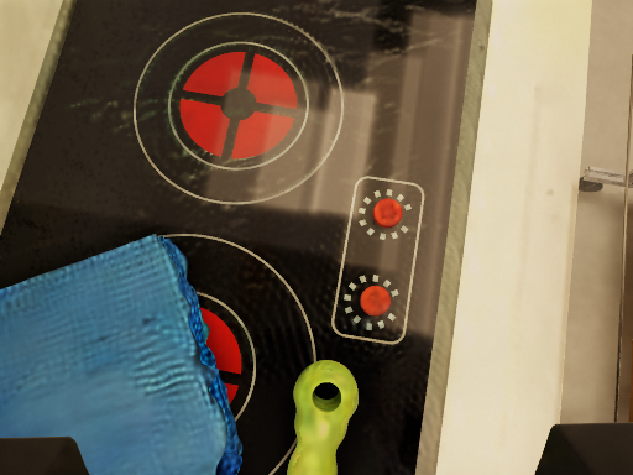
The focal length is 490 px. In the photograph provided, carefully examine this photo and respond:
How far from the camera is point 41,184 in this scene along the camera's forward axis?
208 millimetres

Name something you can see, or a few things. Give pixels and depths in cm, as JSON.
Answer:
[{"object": "green handled spatula", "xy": [320, 440], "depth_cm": 16.9}]

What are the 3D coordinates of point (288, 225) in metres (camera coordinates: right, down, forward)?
(-0.012, -0.005, 0.205)

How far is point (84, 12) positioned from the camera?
0.23 metres

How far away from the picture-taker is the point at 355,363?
7.62 inches

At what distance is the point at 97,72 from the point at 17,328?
0.11 m

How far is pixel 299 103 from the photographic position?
217 millimetres

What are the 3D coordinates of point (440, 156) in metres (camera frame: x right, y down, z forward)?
(0.053, -0.035, 0.212)

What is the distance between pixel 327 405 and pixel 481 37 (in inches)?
6.81

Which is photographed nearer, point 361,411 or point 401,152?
point 361,411

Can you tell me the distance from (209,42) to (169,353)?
0.449ft

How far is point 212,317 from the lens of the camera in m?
0.20

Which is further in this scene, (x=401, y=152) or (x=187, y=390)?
(x=401, y=152)

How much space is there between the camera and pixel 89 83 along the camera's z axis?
0.22m

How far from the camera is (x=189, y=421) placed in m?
0.18

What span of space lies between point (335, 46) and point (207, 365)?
0.486 feet

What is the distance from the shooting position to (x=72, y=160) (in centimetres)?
21.1
